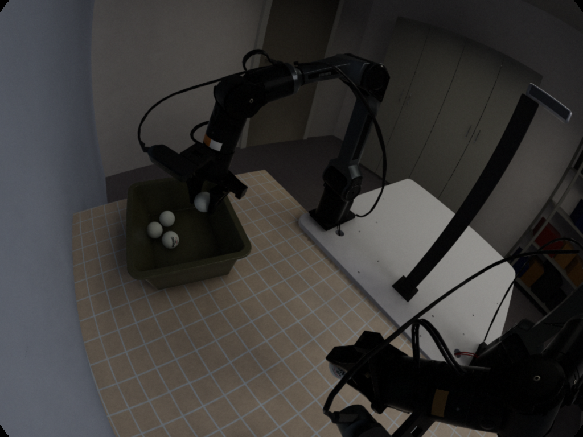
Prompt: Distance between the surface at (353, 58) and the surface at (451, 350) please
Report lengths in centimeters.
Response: 66.7 cm

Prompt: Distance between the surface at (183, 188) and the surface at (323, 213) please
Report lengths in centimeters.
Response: 37.8 cm

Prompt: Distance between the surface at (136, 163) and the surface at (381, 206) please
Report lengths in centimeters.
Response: 212.1 cm

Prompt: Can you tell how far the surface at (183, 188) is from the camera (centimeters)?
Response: 60.0 cm

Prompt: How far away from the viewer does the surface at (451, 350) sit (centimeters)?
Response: 44.1 cm

